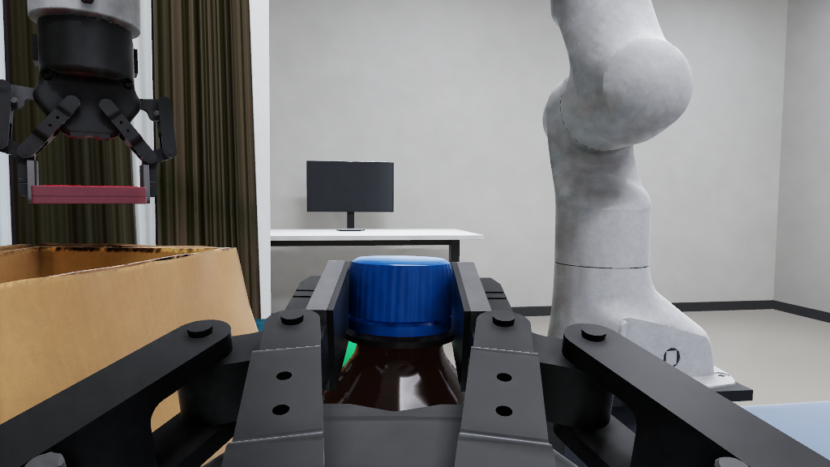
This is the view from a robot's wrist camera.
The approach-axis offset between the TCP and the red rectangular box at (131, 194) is 30.3 cm.
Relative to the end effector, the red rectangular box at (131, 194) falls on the left.
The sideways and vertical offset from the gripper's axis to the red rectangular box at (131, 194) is 24.3 cm left and 3.7 cm down.
